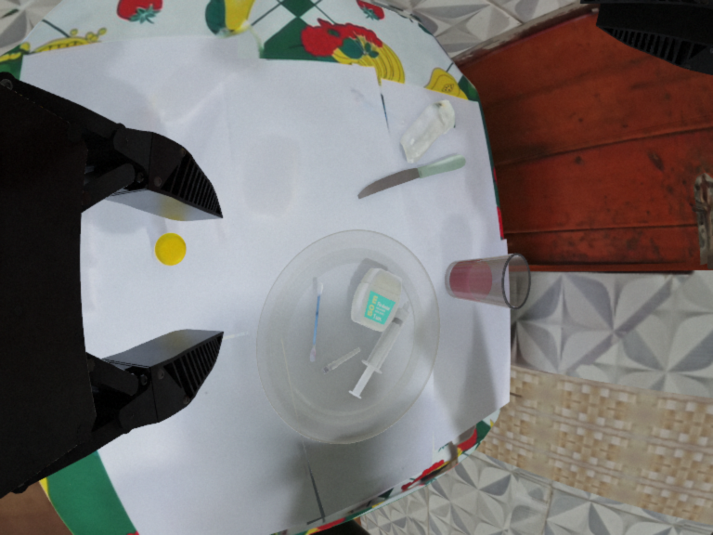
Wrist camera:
3D dist pixel (484, 134) to the clear cup at (485, 284) (centimetres)	27.5
camera range to the clear cup at (485, 284) (centimetres)	40.3
pixel (536, 268) camera range (centimetres)	58.4
farther item, the white packet at (444, 117) vs the syringe at (394, 325)	white packet
